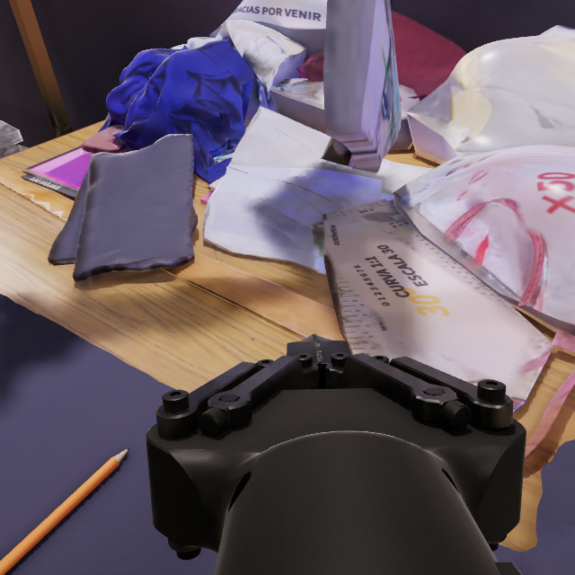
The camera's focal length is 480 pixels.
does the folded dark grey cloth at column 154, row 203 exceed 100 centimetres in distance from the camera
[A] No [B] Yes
A
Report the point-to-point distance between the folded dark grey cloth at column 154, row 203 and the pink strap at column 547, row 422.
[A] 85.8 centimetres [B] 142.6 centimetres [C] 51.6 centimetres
C
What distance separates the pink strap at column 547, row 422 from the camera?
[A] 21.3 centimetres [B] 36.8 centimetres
B
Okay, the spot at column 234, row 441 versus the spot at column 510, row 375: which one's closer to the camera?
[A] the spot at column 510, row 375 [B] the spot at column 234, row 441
B
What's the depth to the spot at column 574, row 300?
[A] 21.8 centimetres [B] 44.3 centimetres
B
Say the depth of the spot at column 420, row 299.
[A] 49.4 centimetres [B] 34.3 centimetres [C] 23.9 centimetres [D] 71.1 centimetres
A
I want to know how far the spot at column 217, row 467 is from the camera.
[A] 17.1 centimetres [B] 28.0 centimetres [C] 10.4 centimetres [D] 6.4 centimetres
C
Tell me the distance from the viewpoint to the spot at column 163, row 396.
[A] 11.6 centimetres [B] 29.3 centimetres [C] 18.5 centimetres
A
